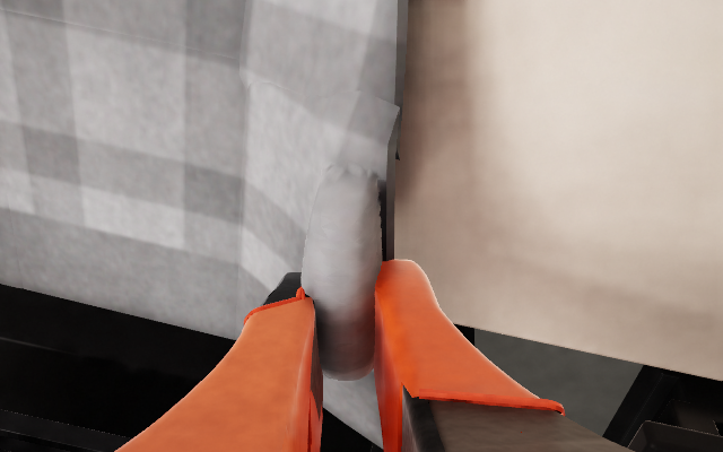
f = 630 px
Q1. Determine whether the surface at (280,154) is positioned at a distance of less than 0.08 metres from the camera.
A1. no

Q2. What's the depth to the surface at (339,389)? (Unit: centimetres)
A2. about 14.8 centimetres

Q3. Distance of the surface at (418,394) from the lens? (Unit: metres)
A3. about 0.077 metres

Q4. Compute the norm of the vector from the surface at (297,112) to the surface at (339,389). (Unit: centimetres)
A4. about 6.7 centimetres

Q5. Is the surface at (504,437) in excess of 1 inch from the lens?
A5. yes

